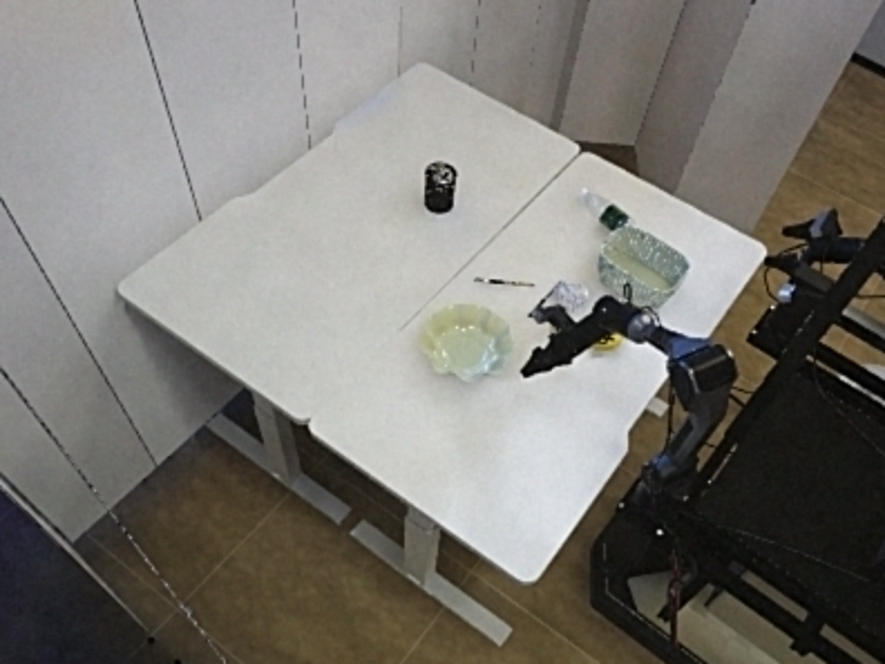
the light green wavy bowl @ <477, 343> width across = 0.2 m
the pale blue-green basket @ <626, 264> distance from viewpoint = 2.0 m
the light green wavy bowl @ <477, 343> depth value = 1.8 m
